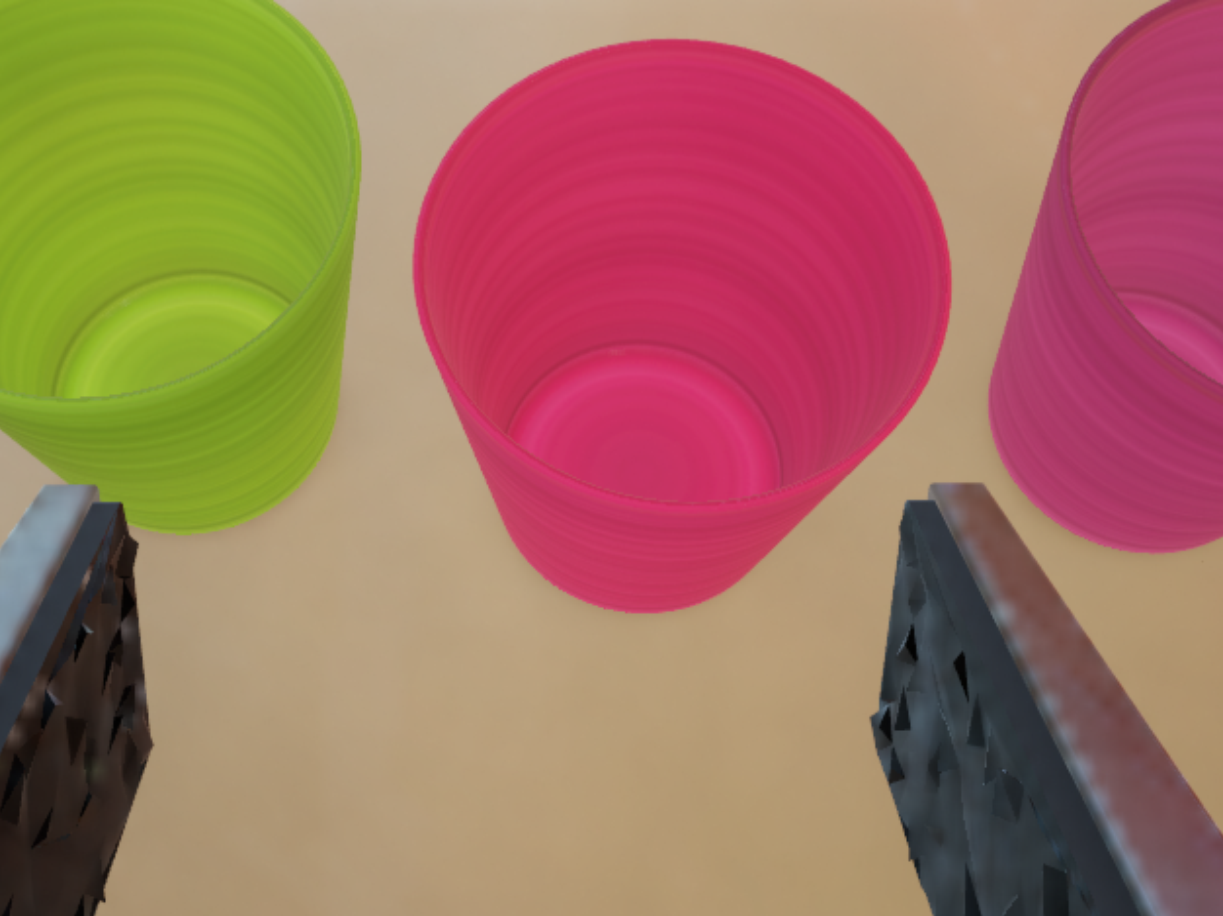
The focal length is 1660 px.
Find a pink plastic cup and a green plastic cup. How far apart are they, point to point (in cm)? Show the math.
Pink plastic cup: pixel (639, 405), depth ≈ 31.2 cm
Green plastic cup: pixel (59, 202), depth ≈ 28.9 cm
Gap in the image plane ≈ 10.9 cm
Depth gap = 31.2 - 28.9 = 2.3 cm
Straight-line distance = √(gap in the image plane² + depth gap²) = √(10.9² + 2.3²) = 11.1 cm
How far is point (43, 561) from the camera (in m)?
0.111
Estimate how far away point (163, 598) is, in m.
0.299
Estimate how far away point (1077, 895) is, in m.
0.084
